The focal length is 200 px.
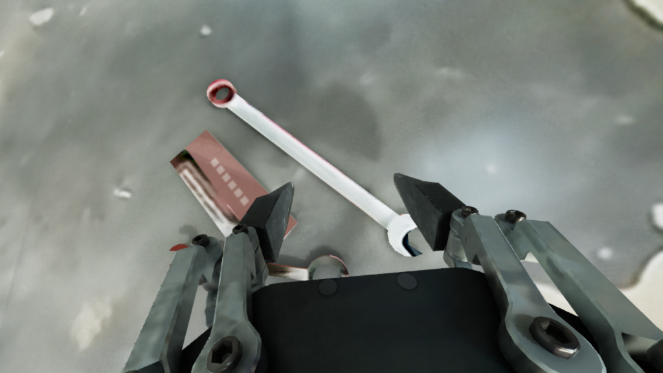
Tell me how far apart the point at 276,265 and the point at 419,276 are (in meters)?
0.12

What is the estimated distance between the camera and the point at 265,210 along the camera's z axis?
90 millimetres

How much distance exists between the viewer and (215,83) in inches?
6.63

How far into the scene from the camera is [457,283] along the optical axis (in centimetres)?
4.7

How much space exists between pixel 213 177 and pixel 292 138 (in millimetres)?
71

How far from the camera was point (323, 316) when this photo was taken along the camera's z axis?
0.141 feet

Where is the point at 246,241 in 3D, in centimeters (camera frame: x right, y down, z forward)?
(-2.6, 1.7, 6.0)

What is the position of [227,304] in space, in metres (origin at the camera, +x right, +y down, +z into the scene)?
(-0.022, 0.024, 0.041)

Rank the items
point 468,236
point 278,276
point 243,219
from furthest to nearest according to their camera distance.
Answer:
point 278,276, point 243,219, point 468,236

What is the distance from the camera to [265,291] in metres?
0.05

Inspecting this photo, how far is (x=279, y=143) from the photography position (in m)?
0.16

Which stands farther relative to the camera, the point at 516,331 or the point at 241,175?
the point at 241,175

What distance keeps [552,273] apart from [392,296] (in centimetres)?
3.7

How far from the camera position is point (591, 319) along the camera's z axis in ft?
0.12

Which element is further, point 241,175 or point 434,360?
point 241,175

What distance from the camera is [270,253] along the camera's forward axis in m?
0.09
